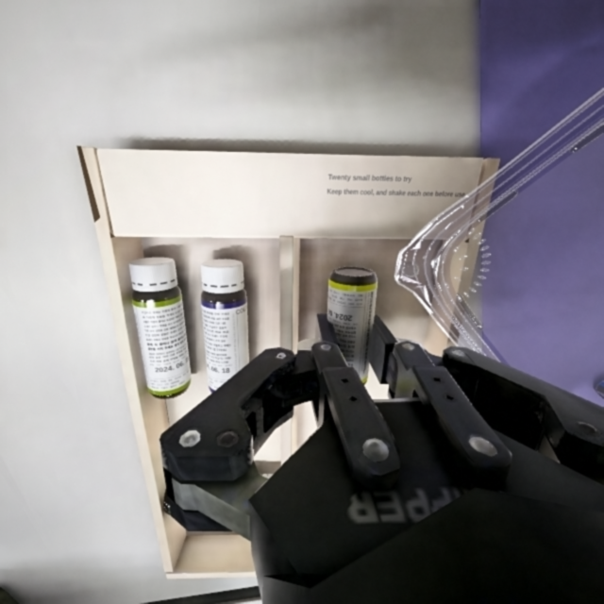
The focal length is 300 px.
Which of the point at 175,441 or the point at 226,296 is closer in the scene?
the point at 175,441

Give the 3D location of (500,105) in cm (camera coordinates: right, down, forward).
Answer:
(9.9, -9.8, 14.9)

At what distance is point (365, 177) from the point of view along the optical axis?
5.30 inches

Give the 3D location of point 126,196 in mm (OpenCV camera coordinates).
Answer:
(-78, -47, 133)

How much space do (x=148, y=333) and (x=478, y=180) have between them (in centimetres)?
17.8

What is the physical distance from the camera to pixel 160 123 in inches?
5.84

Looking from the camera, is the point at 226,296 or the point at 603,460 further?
the point at 226,296

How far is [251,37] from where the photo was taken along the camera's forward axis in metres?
0.139

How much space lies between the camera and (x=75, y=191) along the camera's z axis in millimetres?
157

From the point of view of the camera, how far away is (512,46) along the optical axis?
0.142 m

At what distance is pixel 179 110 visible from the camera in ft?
0.482

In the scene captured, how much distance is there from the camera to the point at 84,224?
16.2 cm

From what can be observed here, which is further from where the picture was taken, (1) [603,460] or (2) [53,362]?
(2) [53,362]

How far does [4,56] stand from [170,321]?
0.141 metres

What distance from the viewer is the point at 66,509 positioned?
22.9 cm

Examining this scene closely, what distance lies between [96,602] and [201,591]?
3.67 inches

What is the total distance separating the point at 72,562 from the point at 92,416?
0.154 m
